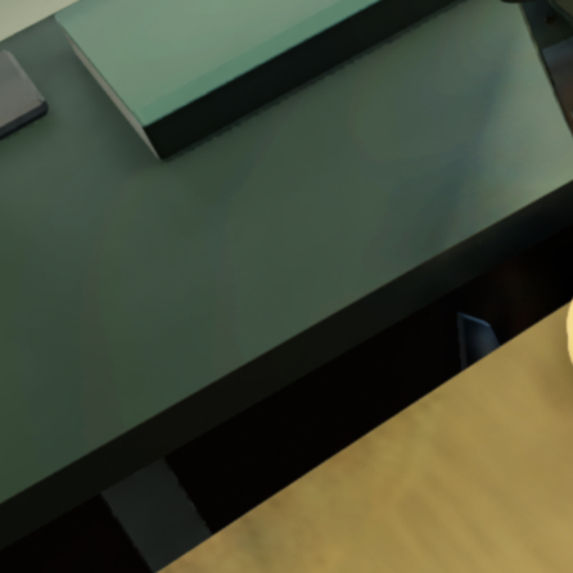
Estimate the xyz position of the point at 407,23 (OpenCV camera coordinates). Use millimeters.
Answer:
(64, -138, 749)

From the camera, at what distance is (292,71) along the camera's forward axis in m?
0.74

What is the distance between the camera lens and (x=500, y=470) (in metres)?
0.30

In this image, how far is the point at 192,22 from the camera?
817mm

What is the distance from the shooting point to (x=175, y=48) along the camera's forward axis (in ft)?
2.60

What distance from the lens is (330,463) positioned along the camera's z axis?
1.068 feet

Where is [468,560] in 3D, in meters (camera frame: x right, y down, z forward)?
(0.035, 0.053, 0.280)

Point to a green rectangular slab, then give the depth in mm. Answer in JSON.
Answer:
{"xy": [244, 13], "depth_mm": 791}

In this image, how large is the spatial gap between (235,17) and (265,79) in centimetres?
6.9

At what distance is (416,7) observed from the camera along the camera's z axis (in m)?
0.75

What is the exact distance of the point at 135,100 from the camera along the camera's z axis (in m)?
0.75

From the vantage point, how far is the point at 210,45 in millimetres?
771
